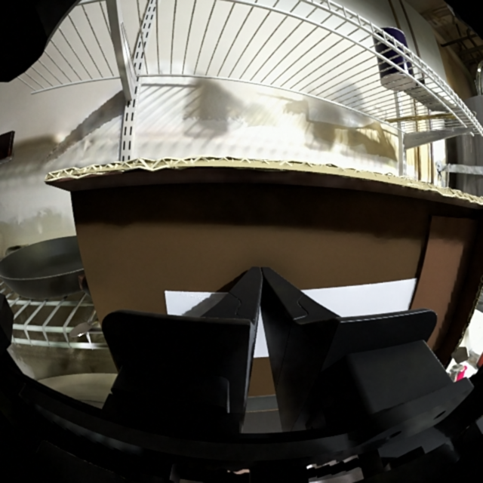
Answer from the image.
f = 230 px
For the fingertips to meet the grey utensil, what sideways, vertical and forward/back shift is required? left 14.2 cm, down 7.0 cm and forward 2.1 cm
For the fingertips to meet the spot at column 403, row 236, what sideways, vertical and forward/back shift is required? right 8.7 cm, up 1.9 cm and forward 0.9 cm
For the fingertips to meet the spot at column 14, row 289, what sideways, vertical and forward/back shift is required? left 26.6 cm, down 5.3 cm and forward 3.3 cm
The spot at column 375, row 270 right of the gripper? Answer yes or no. yes
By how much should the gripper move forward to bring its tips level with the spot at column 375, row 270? 0.6 cm
